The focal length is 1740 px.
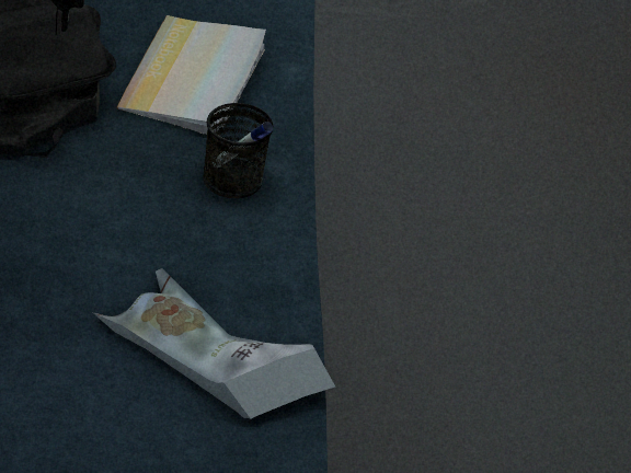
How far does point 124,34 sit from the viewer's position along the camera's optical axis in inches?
101.72

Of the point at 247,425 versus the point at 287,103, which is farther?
the point at 287,103

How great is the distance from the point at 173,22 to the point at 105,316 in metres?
0.610

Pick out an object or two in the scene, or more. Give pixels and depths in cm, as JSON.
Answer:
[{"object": "black mesh pen cup", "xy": [225, 183], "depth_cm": 232.3}, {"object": "white nut snack bag", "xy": [278, 377], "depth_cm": 205.0}]

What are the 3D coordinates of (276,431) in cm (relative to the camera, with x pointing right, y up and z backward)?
(-4.6, -22.9, -204.0)

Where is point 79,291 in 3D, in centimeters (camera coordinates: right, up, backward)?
(-29.5, -6.9, -217.2)

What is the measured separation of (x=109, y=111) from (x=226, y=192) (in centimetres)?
23.1

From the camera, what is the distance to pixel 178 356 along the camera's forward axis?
207.9 cm

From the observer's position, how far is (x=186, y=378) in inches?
82.13

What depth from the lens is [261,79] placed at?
8.342 ft

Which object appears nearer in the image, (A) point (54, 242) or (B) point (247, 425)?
(B) point (247, 425)

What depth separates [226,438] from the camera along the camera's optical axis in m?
2.023

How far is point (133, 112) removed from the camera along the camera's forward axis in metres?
2.445

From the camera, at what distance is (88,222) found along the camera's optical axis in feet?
7.442

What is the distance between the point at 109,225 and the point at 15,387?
12.18 inches

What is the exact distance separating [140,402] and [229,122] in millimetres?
472

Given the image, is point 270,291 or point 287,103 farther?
point 287,103

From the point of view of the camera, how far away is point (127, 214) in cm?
229.0
